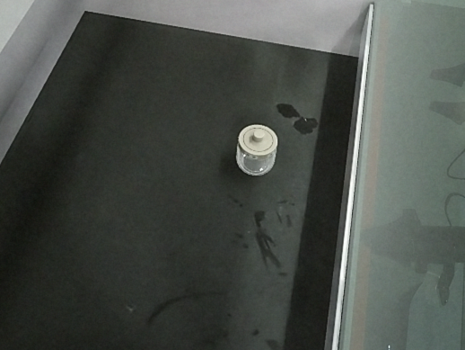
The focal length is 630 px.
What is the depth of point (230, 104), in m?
1.466
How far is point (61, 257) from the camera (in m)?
1.213
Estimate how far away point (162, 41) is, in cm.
160.8
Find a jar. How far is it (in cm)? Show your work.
Pixel: (266, 157)
Edge pixels: (253, 175), (260, 125)
Apparent size = sqrt((260 - 253)^2 + (175 - 125)^2) = 50 px
Physical size ≈ 10.5 cm
Distance = focal length * physical size / apparent size = 630 * 10.5 / 50 = 132.3 cm
